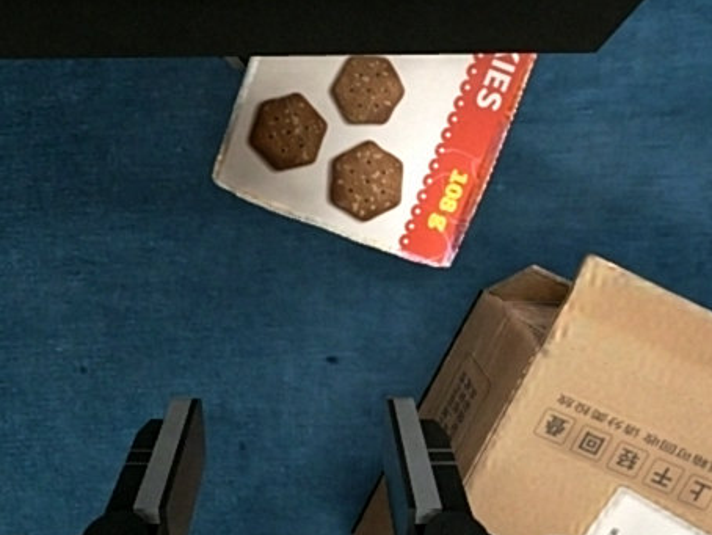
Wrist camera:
A string stretched from pixel column 405, row 465 to pixel column 494, row 424 would measure 10.8 cm.
Seen from the camera, pixel column 606, row 278 lies at a depth of 22.0 cm.
Between pixel column 559, row 50 and pixel column 334, row 10, the distance is 3.4 cm.
